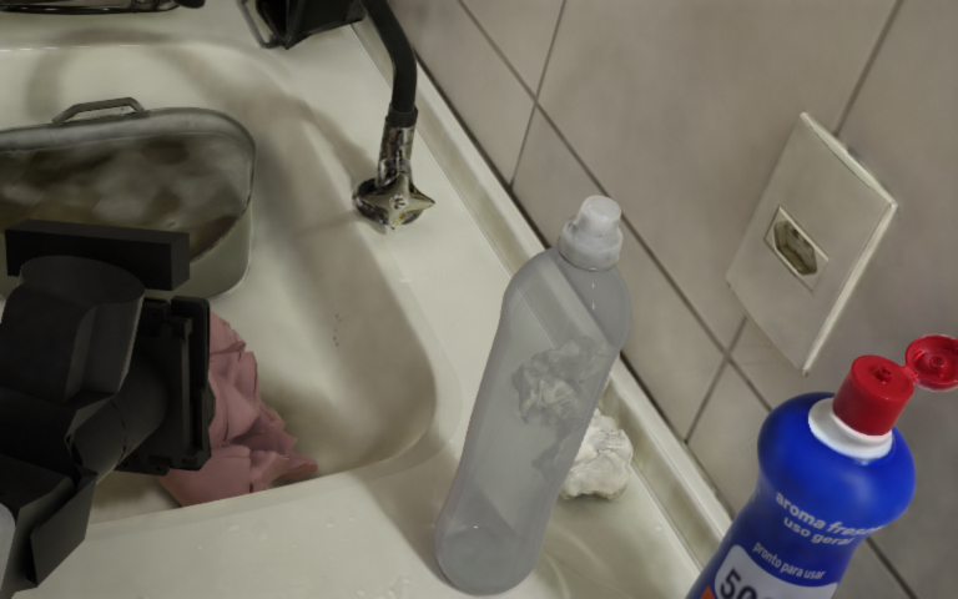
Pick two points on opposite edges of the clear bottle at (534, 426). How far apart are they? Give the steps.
Actual size ~ 5.7 cm
Edges: (474, 406), (582, 442)
Size in the image = sqrt((582 - 474)**2 + (442 - 406)**2) = 114 px
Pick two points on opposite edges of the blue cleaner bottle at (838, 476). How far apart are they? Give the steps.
Actual size ~ 6.7 cm
Edges: (757, 440), (907, 507)
Size in the image = sqrt((907 - 757)**2 + (507 - 440)**2) = 164 px
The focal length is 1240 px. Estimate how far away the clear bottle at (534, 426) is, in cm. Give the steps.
Distance = focal length * actual size / size in the image = 1240 * 5.7 / 114 = 62.0 cm
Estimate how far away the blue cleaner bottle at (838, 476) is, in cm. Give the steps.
Distance = focal length * actual size / size in the image = 1240 * 6.7 / 164 = 50.7 cm
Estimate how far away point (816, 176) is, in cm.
61.9
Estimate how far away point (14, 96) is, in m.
1.00
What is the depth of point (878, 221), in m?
0.59
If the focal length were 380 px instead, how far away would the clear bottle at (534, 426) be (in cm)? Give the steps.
Distance = focal length * actual size / size in the image = 380 * 5.7 / 114 = 19.0 cm
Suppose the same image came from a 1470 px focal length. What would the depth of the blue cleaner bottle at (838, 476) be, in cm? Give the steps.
Distance = focal length * actual size / size in the image = 1470 * 6.7 / 164 = 60.1 cm
